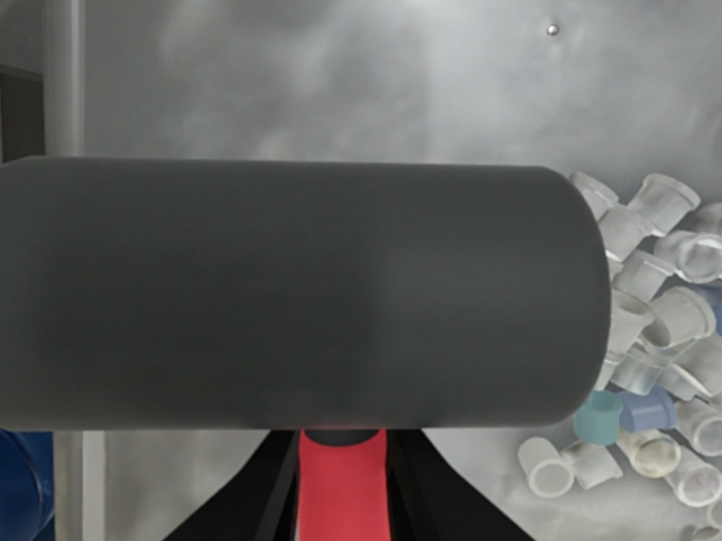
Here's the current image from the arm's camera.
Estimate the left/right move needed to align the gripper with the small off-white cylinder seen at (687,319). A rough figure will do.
right 12 centimeters
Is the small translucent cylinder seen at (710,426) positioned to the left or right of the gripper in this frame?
right
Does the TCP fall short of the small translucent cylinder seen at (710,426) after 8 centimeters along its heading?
no
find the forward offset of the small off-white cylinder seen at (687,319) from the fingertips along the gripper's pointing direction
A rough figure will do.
~4 centimeters
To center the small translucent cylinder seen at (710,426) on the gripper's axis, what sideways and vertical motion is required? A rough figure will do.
right 16 centimeters, then down 6 centimeters
